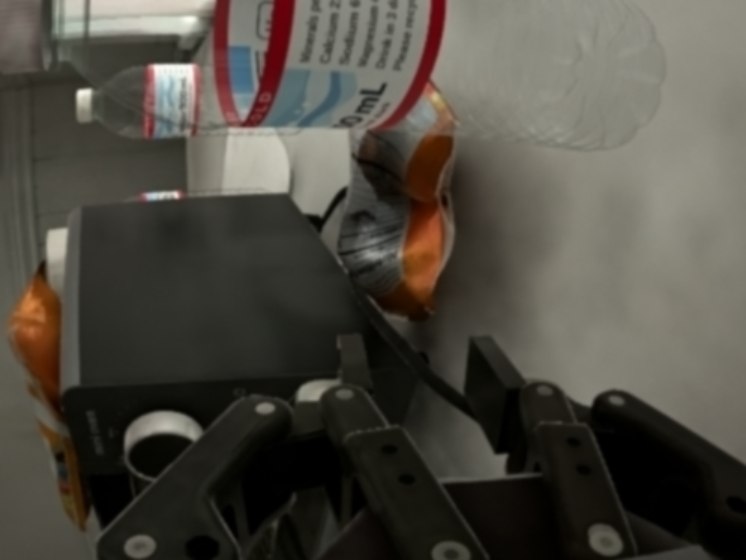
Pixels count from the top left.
Input: How far to go forward till I'm level with the orange packet @ (391, 228)? A rough figure will do.
Output: 10 cm.
Input: Would the gripper still be short of the spot at pixel (376, 173) after advancing 20 cm in the direction it points?
Output: No.
Input: Determine whether the gripper is lined up with the orange packet @ (391, 228) to a tolerance of 1.3 cm.
Output: No.
Input: which direction should the robot hand go, and how much, to face the spot at pixel (89, 482) straight on
A rough figure will do.
Output: Left by 17 cm; down by 12 cm.
Input: What's the approach distance from the fingertips to the spot at pixel (89, 482)? A rough figure will do.
Output: 9 cm.
Input: distance from camera to the spot at pixel (595, 326)? A rough figure will do.
Output: 20 cm.
Input: What vertical offset, in the gripper frame, lies between the spot at pixel (376, 173) and the gripper's approach axis? A rough figure will do.
Output: Up by 5 cm.
